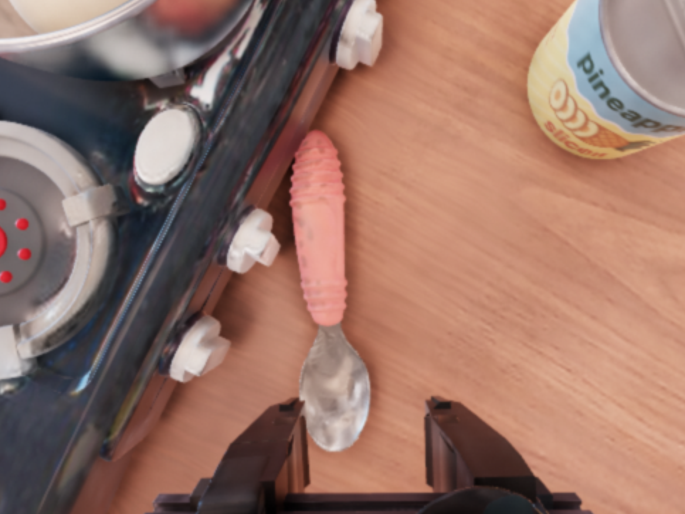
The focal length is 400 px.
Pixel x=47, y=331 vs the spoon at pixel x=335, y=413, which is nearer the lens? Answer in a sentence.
When pixel x=47, y=331 and the spoon at pixel x=335, y=413 are compared by distance to the camera, the closer is pixel x=47, y=331.

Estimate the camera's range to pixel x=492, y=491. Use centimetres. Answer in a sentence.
Seen from the camera, pixel x=492, y=491 lies at a depth of 7.7 centimeters.

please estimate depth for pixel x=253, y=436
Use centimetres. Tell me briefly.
Pixel x=253, y=436 lies at roughly 10.9 centimeters from the camera.

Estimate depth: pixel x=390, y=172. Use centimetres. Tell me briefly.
The camera sees pixel x=390, y=172 at a depth of 17.5 centimeters.

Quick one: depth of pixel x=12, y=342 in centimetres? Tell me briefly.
The camera sees pixel x=12, y=342 at a depth of 13.7 centimeters.

